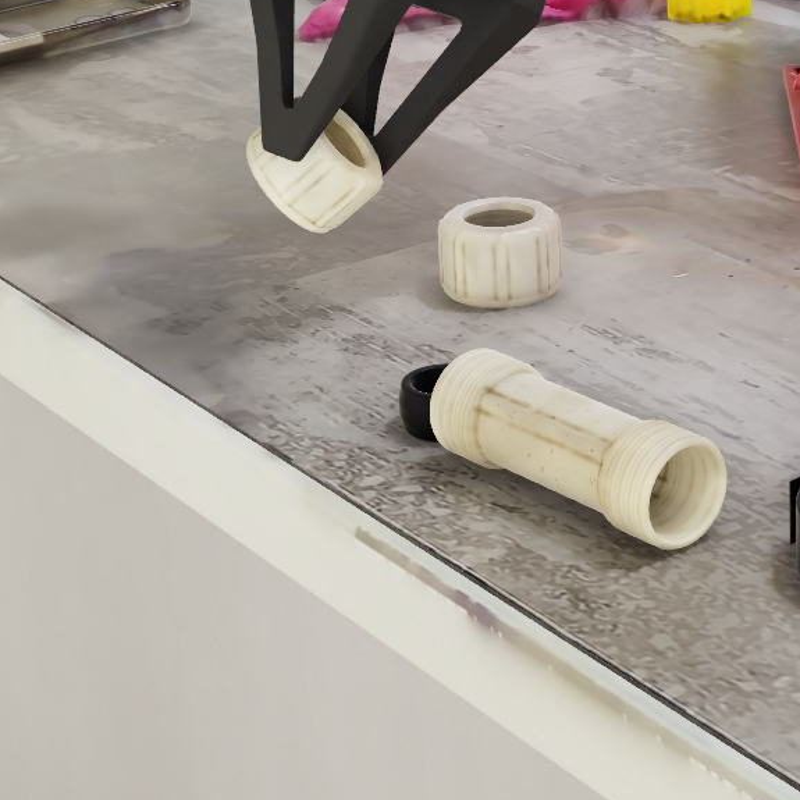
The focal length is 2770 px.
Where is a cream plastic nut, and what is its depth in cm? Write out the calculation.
Pixel: (487, 269)
Edge pixels: (438, 252), (562, 252)
Size in the image = 562 - 438 = 124 px
Physical size ≈ 4.0 cm
Depth = focal length × physical size / size in the image = 2770 × 4.0 / 124 = 89.4 cm
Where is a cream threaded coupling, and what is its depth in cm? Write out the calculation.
Pixel: (489, 405)
Edge pixels: (558, 492), (597, 402)
Size in the image = √((597 - 558)² + (492 - 402)²) = 98 px
Physical size ≈ 2.6 cm
Depth = focal length × physical size / size in the image = 2770 × 2.6 / 98 = 73.5 cm
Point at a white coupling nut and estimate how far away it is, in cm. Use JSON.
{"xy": [292, 185], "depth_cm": 85.3}
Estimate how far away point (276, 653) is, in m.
1.438
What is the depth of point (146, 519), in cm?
154.0
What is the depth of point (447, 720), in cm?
129.4
